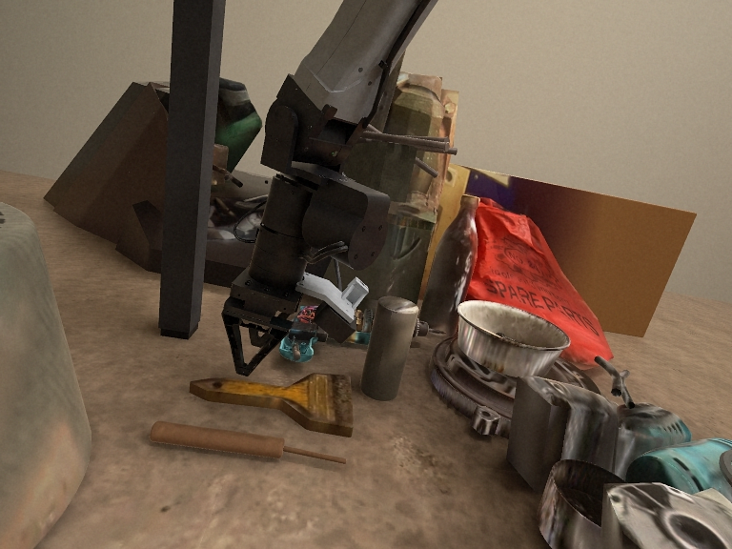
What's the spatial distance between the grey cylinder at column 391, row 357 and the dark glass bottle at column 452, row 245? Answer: approx 11.1 inches
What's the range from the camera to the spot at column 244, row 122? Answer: 32.2 inches from the camera.
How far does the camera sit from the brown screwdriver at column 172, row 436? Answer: 14.6 inches or so.
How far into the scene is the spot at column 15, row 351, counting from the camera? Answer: The camera is 9.9 inches from the spot at column 15, row 351.
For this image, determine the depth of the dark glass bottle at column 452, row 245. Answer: Roughly 27.5 inches from the viewpoint.
